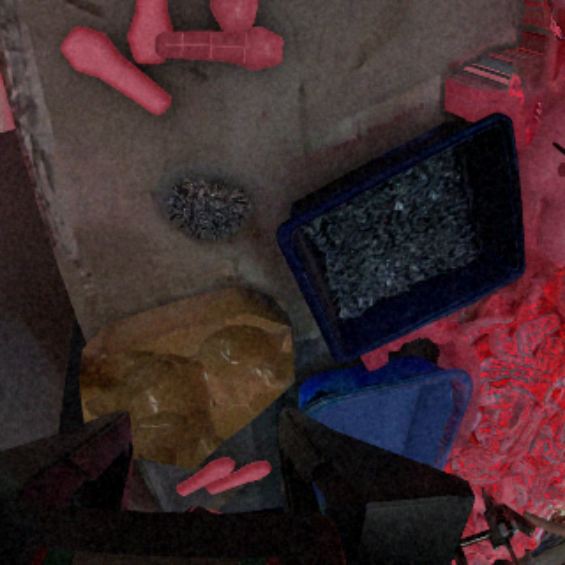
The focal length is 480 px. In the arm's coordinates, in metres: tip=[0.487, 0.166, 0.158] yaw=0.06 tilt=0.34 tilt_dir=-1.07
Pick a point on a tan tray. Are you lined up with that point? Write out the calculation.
Tan tray: at (225, 359)
Spot straight below the gripper: (170, 181)
Offset right in the picture ≈ 0.035 m
Offset up in the picture ≈ -0.154 m
Picture right, in the arm's axes = (cos(yaw), sin(yaw)) = (cos(0.06), sin(0.06)) = (0.998, 0.060)
Picture up, in the arm's axes = (-sin(yaw), cos(yaw)) = (-0.060, 0.998)
Move = offset right * picture right + offset up * picture up = 0.035 * (0.998, 0.060) + (-0.154) * (-0.060, 0.998) = (0.044, -0.152) m
New position = tip + move = (0.487, 0.166) + (0.044, -0.152) = (0.531, 0.014) m
Distance to move = sqrt(0.044^2 + (-0.152)^2) = 0.158 m
Lined up (within 0.02 m)? 0.158 >= 0.02, so no
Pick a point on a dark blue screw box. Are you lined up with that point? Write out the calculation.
Dark blue screw box: at (495, 182)
Spot straight below the gripper: (170, 181)
Offset right in the picture ≈ 0.240 m
Offset up in the picture ≈ 0.012 m
Picture right, in the arm's axes = (cos(yaw), sin(yaw)) = (cos(0.06), sin(0.06)) = (0.998, 0.060)
Picture up, in the arm's axes = (-sin(yaw), cos(yaw)) = (-0.060, 0.998)
Move = offset right * picture right + offset up * picture up = 0.240 * (0.998, 0.060) + 0.012 * (-0.060, 0.998) = (0.239, 0.026) m
New position = tip + move = (0.487, 0.166) + (0.239, 0.026) = (0.726, 0.192) m
Distance to move = sqrt(0.239^2 + 0.026^2) = 0.240 m
Lined up (within 0.02 m)? 0.240 >= 0.02, so no
